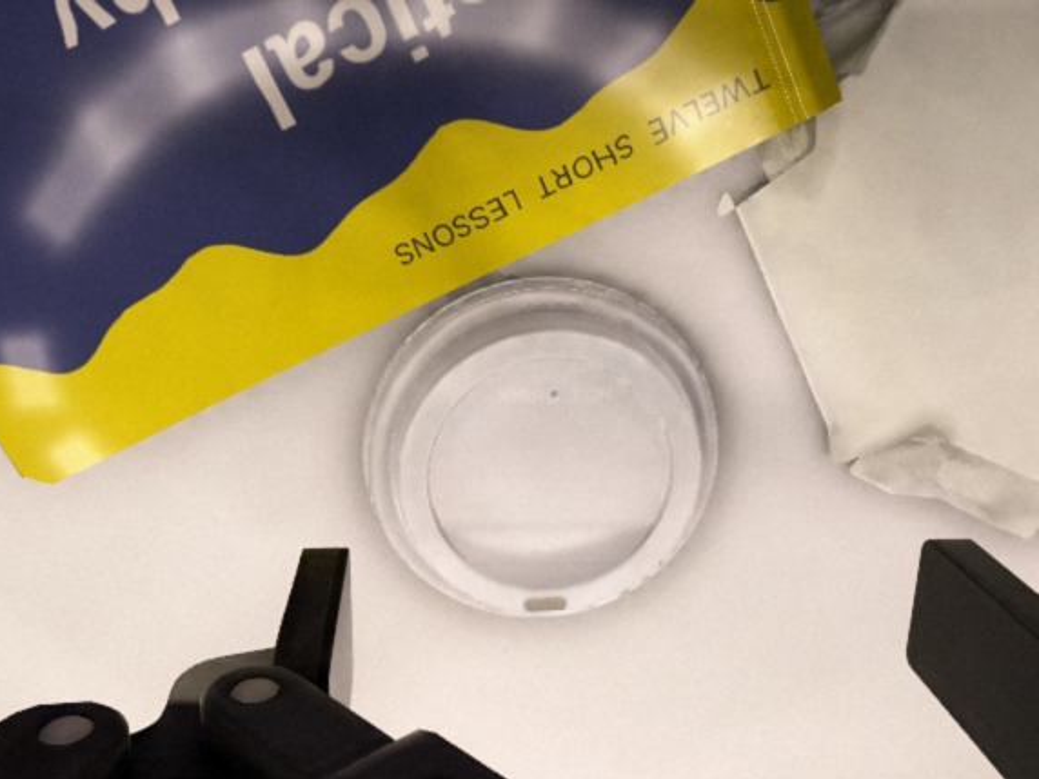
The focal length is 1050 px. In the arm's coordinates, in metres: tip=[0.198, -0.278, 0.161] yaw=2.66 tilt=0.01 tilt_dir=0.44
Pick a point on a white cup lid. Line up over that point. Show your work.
White cup lid: at (478, 429)
Going straight down, the gripper lands at: (556, 407)
Offset right in the picture ~ -0.019 m
Offset up in the picture ~ -0.005 m
Picture right, in the arm's axes = (cos(yaw), sin(yaw)) = (cos(2.66), sin(2.66)) = (-0.886, 0.463)
Picture up, in the arm's axes = (-sin(yaw), cos(yaw)) = (-0.463, -0.886)
Move = offset right * picture right + offset up * picture up = -0.019 * (-0.886, 0.463) + (-0.005) * (-0.463, -0.886) = (0.019, -0.004) m
Target = tip + move = (0.198, -0.278) + (0.019, -0.004) = (0.217, -0.282) m
Distance to move = sqrt(0.019**2 + (-0.004)**2) = 0.019 m
Lined up to begin with (within 0.02 m)? 0.019 < 0.02, so yes
